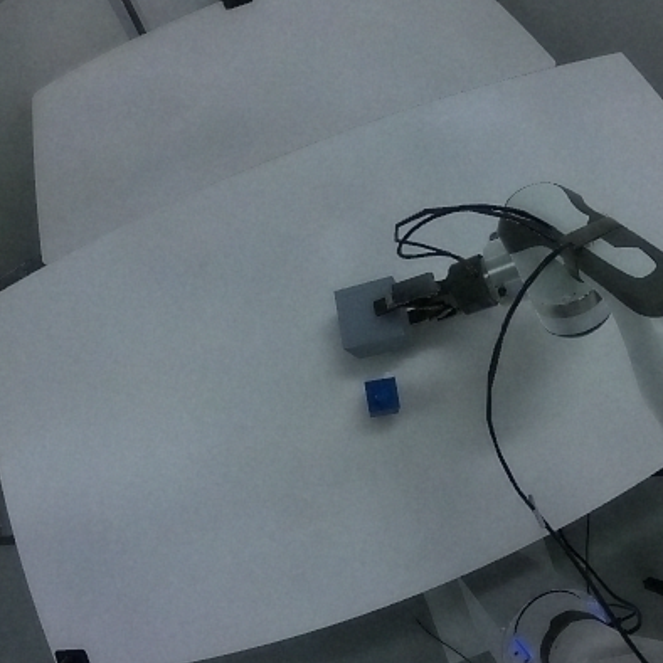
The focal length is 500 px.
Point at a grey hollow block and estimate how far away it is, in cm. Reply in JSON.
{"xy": [354, 328], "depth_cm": 70.7}
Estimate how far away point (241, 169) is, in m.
0.914
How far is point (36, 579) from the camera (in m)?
0.749
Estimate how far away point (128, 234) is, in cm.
91.1
